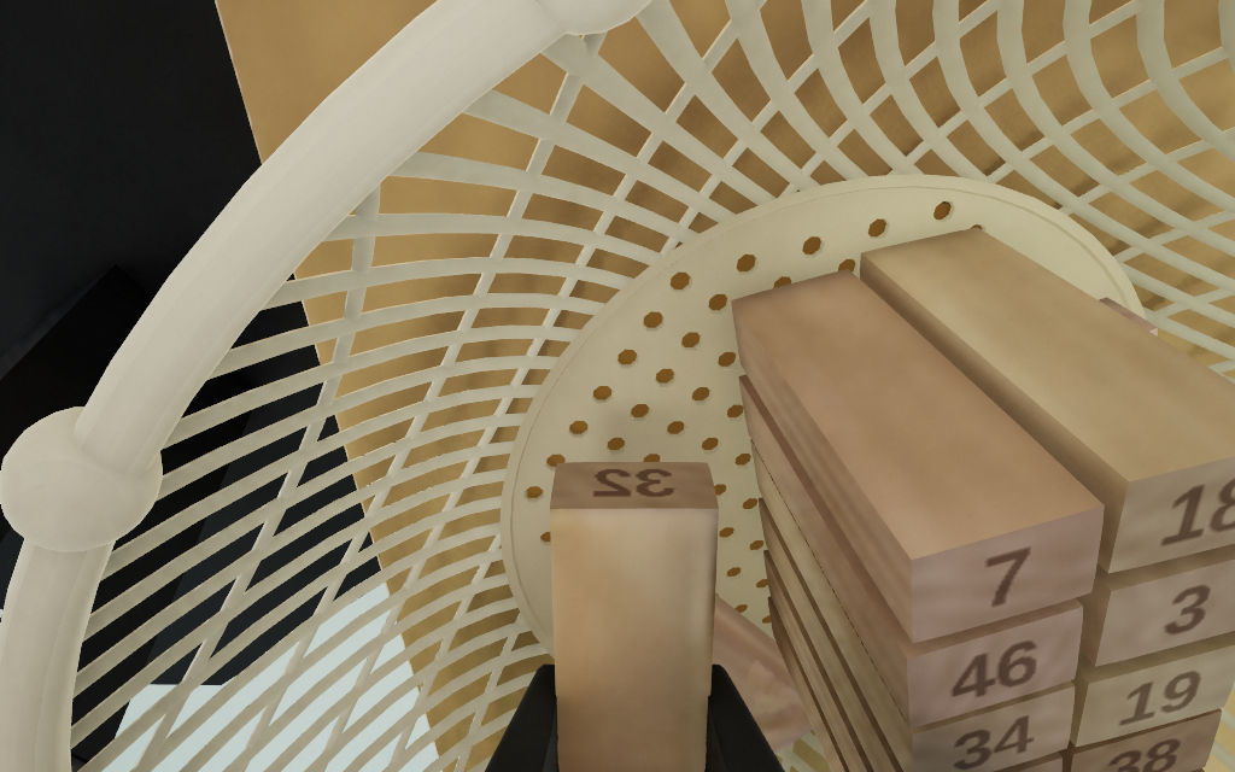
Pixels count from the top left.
Across, is the wooden block located at (x=899, y=458) bigger than 37 millimeters?
Answer: no
Looking at this photo, is the cream basket or the wooden block located at (x=899, y=458) farther from where the picture was taken?
Answer: Probably the cream basket.
Please give distance of the wooden block located at (x=899, y=458) from the cream basket located at (x=668, y=376). In mm, please.
Answer: It's about 60 millimeters.
